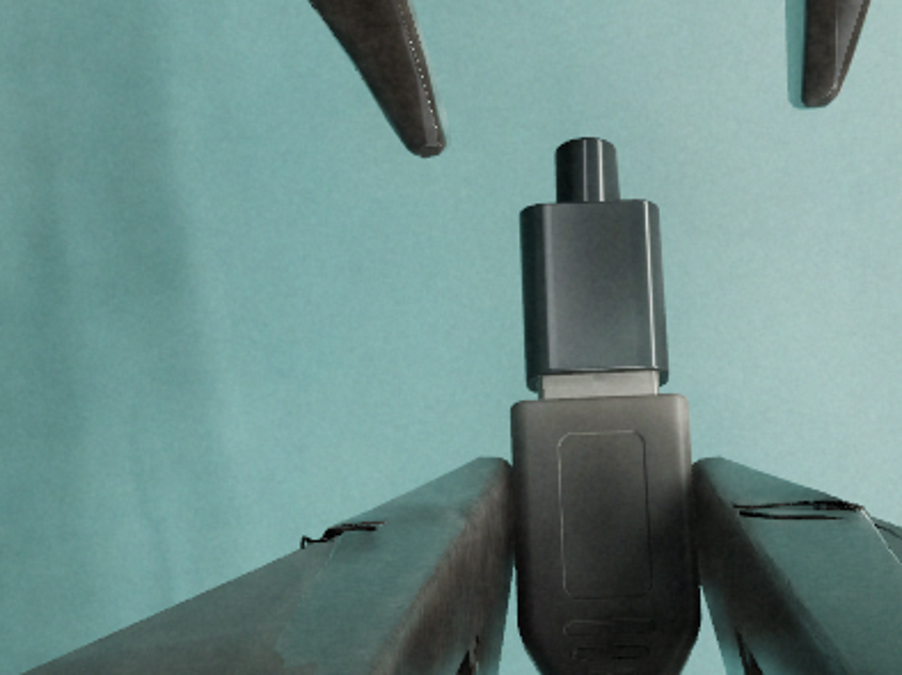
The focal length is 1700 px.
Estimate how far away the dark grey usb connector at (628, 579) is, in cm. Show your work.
Actual span ≈ 1.7 cm
Edges: (515, 585), (700, 576)
Apparent span = √((700 − 515)² + (585 − 576)²) = 185 px
Distance = focal length × actual span / apparent span = 1700 × 1.7 / 185 = 15.6 cm
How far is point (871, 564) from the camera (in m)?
0.12
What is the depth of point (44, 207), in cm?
23.3
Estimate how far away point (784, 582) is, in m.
0.12
